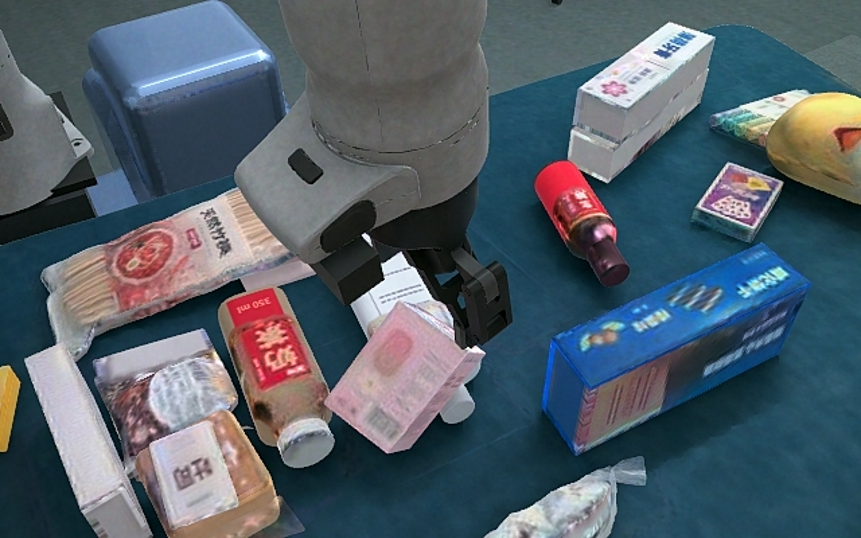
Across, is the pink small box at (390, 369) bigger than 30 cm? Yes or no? No.
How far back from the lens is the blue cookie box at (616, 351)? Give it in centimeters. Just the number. 56.5
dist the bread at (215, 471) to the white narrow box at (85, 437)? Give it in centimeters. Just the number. 9.4
